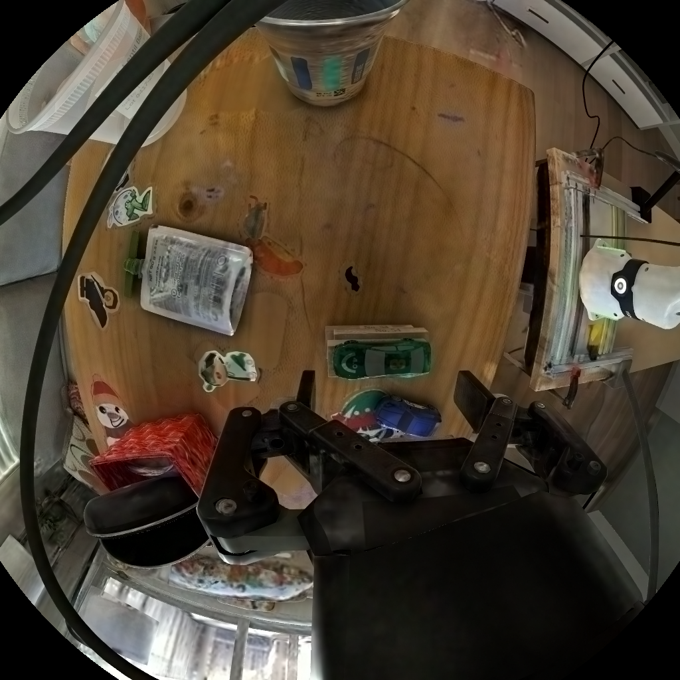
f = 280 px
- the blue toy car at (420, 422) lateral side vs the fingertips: Right.
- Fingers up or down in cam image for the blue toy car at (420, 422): Down.
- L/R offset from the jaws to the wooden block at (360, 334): Left by 1.1 centimeters.
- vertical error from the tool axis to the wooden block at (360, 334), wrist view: Up by 1.3 centimeters.
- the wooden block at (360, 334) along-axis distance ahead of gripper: 4.7 centimeters.
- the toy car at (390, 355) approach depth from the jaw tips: 1.4 centimeters.
